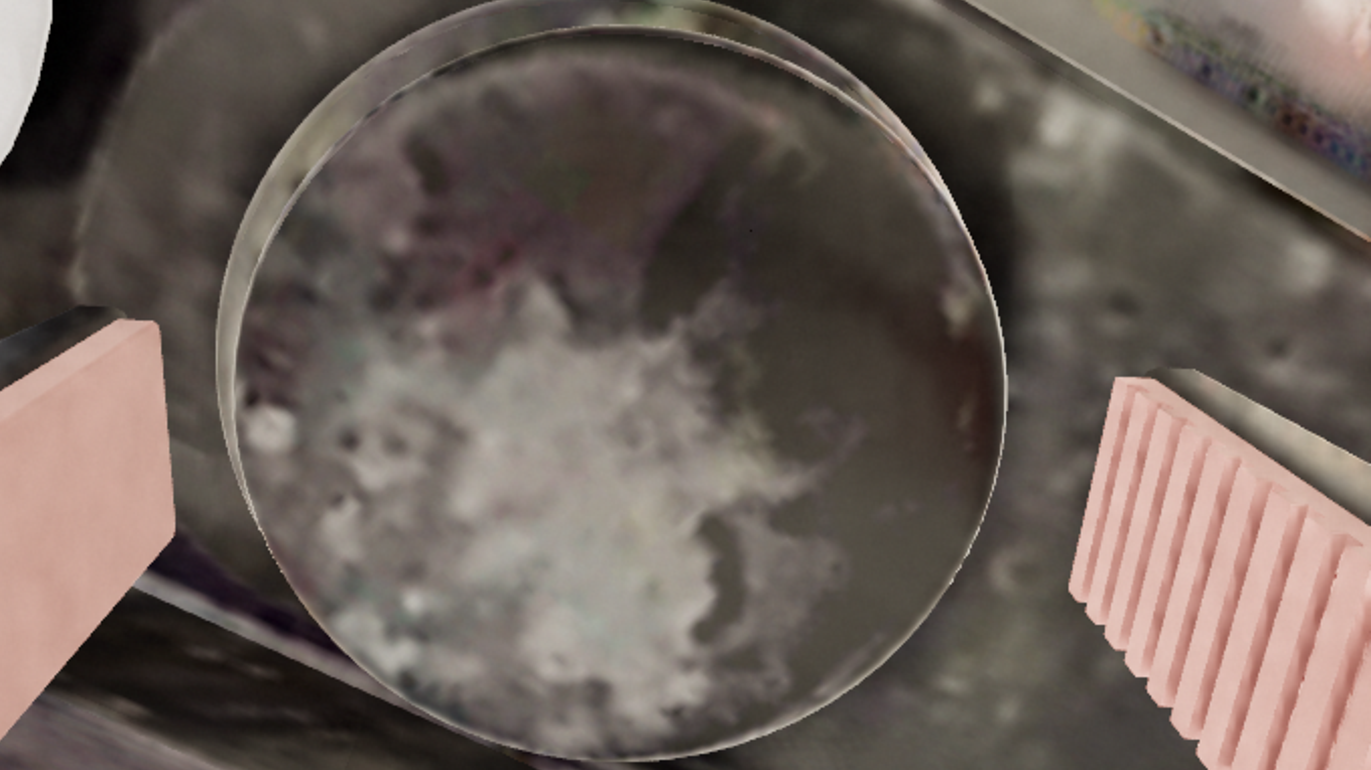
How much is the width of the round container in cm? No need to be exact. Answer: 7
Find the depth of the round container. I need it in cm. No need to be exact. Answer: 11
